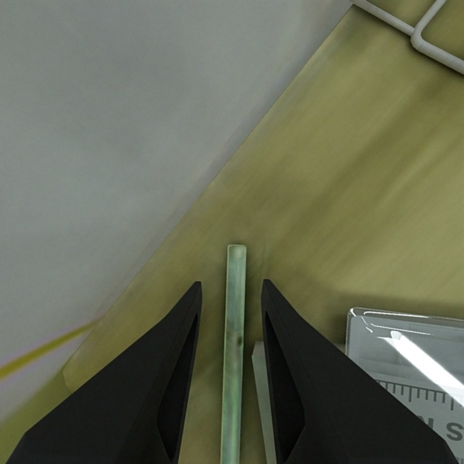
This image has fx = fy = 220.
[request] How much should the hand move up or down, in its own frame, to line up with the point at (302, 220)?
[reply] 2.0 centimetres up.
[request] How far should the end effector advance along its axis to be level with the point at (396, 241)?
[reply] 2.2 centimetres.
[request] Is the point at (396, 241) right of the gripper or left of it?
(A) right (B) left
[reply] (A) right
[request] Approach-axis distance from fingertips to the point at (302, 220), please.
(A) 12.7 centimetres (B) 2.0 centimetres (C) 6.9 centimetres (D) 3.7 centimetres
[reply] (D) 3.7 centimetres
[request] What's the left-right and up-down distance between where the gripper is pointing and the point at (441, 162)?
(A) 11.0 centimetres right, 5.4 centimetres up (B) 11.0 centimetres left, 5.4 centimetres down (C) 11.0 centimetres left, 5.4 centimetres up (D) 11.0 centimetres right, 5.4 centimetres down
[reply] (A) 11.0 centimetres right, 5.4 centimetres up
[request] How far does the TCP still need to travel forward to reach the level of the point at (441, 162)?
(A) 4.0 centimetres (B) 6.8 centimetres (C) 11.6 centimetres
[reply] (A) 4.0 centimetres
